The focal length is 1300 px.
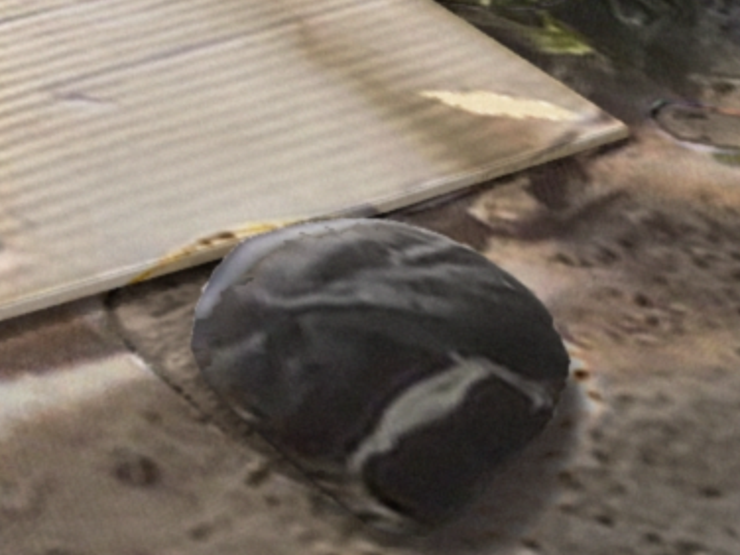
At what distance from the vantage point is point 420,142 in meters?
0.476

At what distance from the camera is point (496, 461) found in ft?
1.059

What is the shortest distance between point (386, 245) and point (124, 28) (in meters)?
0.235

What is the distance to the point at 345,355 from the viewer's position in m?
0.346

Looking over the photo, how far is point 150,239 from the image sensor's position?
0.435 metres

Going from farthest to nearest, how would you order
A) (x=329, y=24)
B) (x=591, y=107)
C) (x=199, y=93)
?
(x=329, y=24) → (x=199, y=93) → (x=591, y=107)

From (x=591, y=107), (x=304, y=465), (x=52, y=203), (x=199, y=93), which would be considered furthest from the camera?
(x=199, y=93)

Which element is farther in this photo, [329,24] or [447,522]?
[329,24]

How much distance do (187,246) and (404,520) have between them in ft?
0.487

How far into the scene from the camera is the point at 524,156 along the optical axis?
0.464m

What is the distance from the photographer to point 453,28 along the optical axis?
0.547m

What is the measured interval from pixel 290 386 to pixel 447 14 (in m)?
0.259

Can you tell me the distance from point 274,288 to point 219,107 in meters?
0.155

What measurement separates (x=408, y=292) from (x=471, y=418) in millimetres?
53

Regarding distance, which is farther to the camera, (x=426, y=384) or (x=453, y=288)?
(x=453, y=288)

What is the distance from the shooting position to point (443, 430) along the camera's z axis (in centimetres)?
32.5

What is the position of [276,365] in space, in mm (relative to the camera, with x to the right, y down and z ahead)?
(-25, 24, 354)

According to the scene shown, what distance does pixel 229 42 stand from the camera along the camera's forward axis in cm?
55.4

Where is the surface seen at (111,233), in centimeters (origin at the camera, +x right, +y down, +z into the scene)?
(-8.8, -1.5, 44.0)

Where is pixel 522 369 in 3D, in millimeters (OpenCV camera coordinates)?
(41, 24, 349)

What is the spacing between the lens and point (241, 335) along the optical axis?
1.206ft

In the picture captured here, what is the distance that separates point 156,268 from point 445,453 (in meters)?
0.143

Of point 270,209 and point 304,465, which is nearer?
point 304,465
